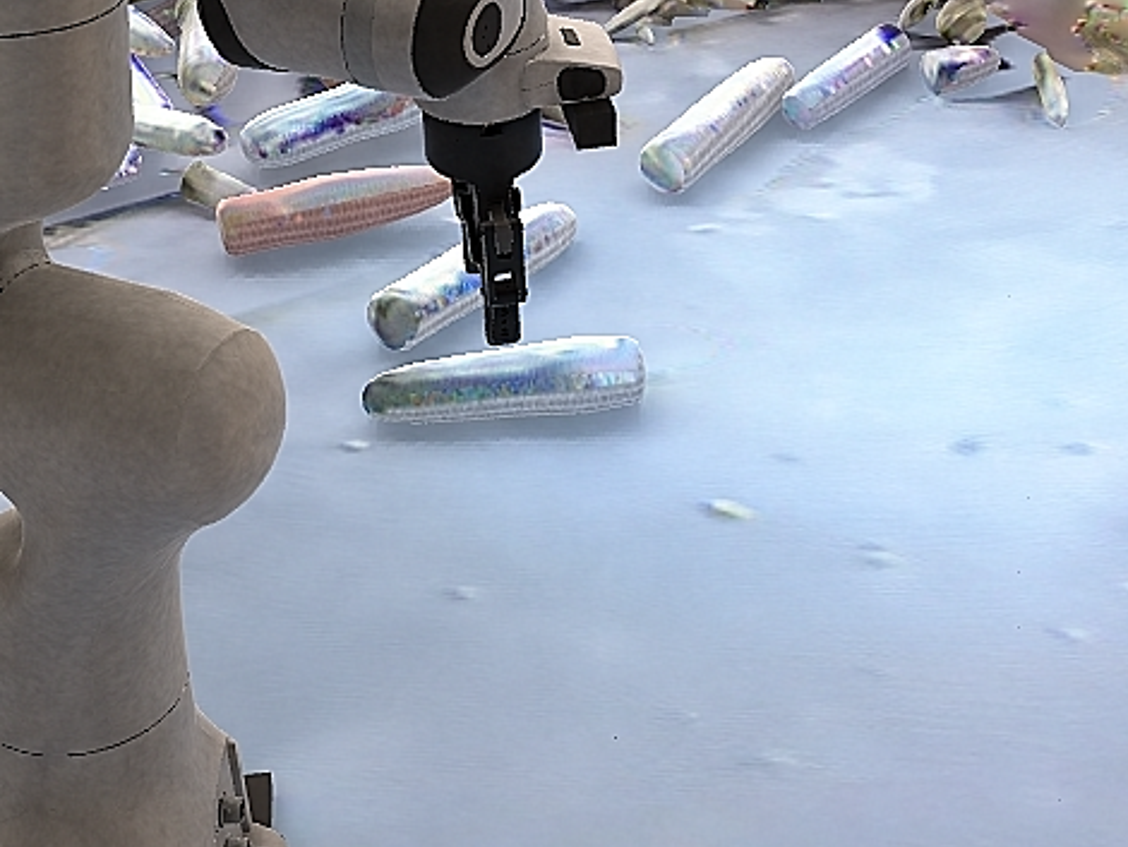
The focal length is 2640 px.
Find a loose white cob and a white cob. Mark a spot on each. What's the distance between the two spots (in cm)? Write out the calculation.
Loose white cob: pixel (610, 382), depth ~ 177.3 cm
White cob: pixel (318, 123), depth ~ 203.2 cm
Gap across the image ~ 30.5 cm
Depth gap = 203.2 - 177.3 = 25.9 cm
Total distance = sqrt(gap across the image**2 + depth gap**2) = sqrt(30.5**2 + 25.9**2) = 40.0 cm
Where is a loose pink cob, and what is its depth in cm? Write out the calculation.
Location: (286, 226)
Opposite edges: (327, 175), (342, 237)
Size in the image = sqrt((342 - 327)**2 + (237 - 175)**2) = 64 px
Actual size ~ 4.7 cm
Depth = focal length * actual size / size in the image = 2640 * 4.7 / 64 = 193.9 cm
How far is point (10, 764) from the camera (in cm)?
131.8
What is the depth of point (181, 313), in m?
1.206
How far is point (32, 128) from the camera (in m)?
1.138
